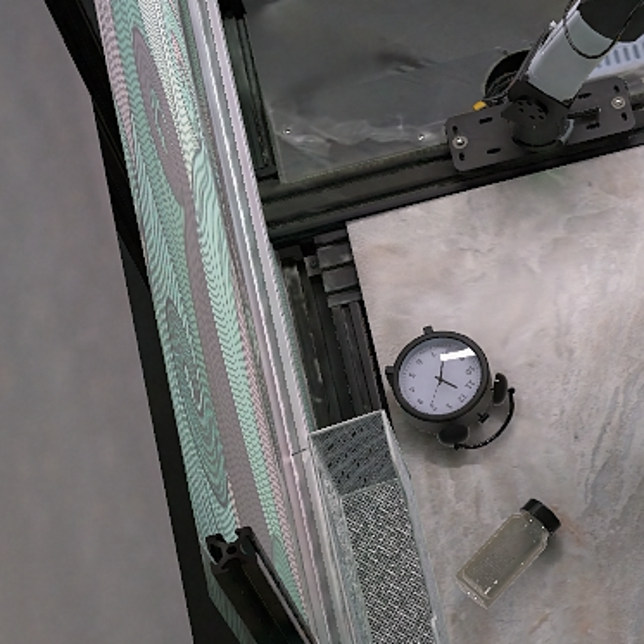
Is the translucent container @ (508, 539) in excess of 1.9 meters from the lens? -> Yep.
Could you work out the distance between the round clock @ (441, 385) and the translucent container @ (508, 539), in m? Answer in a sentence. -> Between the round clock @ (441, 385) and the translucent container @ (508, 539), the distance is 0.19 meters.
I want to know how far the round clock @ (441, 385) is from the camera. Give it in m. Answer in a sentence. -> In camera coordinates, the round clock @ (441, 385) has a depth of 2.60 meters.
Estimate depth: the spot at pixel (180, 71). Give it in m. Answer in a sentence. -> The spot at pixel (180, 71) has a depth from the camera of 2.28 meters.
Are the camera and the spot at pixel (171, 346) separated by more than 4 meters? -> Nope.
Where along the depth axis is the spot at pixel (442, 491), counting from the camera, in m? Answer in a sentence. -> The camera sees the spot at pixel (442, 491) at a depth of 2.59 meters.
How long would a straight line from the spot at pixel (180, 71) to the spot at pixel (487, 358) be, in m? Answer in a sentence. -> The actual distance between the spot at pixel (180, 71) and the spot at pixel (487, 358) is close to 0.54 meters.
